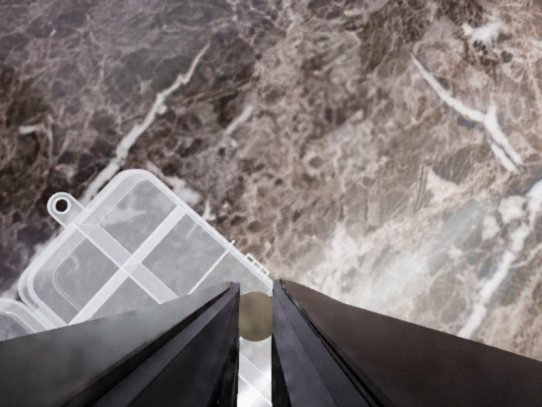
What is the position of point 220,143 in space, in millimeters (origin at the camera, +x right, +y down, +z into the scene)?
(-23, -27, 142)

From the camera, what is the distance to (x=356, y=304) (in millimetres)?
139

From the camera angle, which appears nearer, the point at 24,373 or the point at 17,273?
the point at 24,373

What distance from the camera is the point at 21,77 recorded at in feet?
0.456

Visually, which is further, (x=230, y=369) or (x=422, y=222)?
(x=422, y=222)

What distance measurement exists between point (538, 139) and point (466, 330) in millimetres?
95

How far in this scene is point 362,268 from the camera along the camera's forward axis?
0.140m

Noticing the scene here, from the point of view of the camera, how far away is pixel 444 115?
0.149 m

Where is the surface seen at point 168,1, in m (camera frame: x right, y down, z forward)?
(-0.048, -0.095, 0.146)

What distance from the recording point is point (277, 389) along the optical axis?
60 mm

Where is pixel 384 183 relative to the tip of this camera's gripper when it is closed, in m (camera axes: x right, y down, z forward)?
(0.056, -0.036, 0.066)

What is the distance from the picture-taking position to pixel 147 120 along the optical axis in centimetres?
14.1

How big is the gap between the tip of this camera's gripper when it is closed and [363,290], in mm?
76

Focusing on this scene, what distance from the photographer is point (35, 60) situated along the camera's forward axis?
14.0 centimetres

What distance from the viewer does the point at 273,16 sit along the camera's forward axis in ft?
0.488

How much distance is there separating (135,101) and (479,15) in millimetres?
170

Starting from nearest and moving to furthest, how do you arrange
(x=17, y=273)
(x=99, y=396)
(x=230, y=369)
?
(x=99, y=396), (x=230, y=369), (x=17, y=273)

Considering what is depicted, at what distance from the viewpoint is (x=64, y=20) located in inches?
5.61

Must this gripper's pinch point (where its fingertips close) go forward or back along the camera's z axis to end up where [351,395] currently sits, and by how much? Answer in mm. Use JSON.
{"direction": "back", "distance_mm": 61}

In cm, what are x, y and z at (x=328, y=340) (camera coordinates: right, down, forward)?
(0.5, 1.2, 2.7)

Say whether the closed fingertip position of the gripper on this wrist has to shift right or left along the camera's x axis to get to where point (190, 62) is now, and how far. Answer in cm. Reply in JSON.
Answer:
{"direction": "left", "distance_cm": 3.3}

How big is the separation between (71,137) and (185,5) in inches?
3.18

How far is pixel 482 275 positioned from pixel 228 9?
0.555ft

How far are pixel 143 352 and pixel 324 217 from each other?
12.2 cm

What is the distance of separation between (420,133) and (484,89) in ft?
0.128

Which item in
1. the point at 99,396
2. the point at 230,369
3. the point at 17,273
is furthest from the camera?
the point at 17,273
